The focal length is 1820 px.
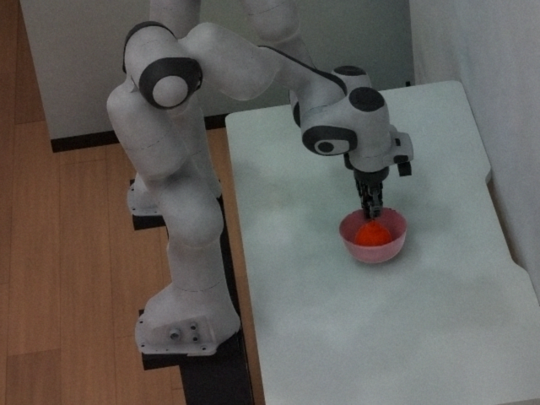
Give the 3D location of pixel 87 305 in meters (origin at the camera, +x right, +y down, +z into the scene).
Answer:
(-0.522, 0.293, 5.217)

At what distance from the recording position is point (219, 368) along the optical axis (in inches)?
151.68

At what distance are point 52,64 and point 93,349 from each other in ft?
3.543

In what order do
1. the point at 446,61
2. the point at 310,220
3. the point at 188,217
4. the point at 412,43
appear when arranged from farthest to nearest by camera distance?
the point at 412,43 → the point at 446,61 → the point at 310,220 → the point at 188,217

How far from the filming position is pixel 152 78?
3388 millimetres

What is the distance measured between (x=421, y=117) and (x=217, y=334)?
0.953m

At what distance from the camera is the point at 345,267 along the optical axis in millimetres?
4018

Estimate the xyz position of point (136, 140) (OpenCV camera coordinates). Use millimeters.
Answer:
(-257, -119, 3510)

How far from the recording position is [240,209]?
4.239 m

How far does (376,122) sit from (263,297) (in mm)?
553

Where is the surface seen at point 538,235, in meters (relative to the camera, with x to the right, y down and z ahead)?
(0.544, 0.068, 3.695)

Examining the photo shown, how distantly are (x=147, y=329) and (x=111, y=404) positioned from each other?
1090mm

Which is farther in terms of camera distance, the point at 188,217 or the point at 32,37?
the point at 32,37

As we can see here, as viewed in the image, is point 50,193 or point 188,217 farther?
point 50,193

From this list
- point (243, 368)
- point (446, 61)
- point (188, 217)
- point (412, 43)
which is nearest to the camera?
point (188, 217)

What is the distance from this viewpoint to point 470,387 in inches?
143.98

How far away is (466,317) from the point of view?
12.579ft

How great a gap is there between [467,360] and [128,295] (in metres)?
1.710

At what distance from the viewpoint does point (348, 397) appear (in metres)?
3.674

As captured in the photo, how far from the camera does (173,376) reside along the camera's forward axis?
4.921 m

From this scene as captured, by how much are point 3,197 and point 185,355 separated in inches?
80.21

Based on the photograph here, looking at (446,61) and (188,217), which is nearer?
(188,217)

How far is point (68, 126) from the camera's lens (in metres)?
5.842
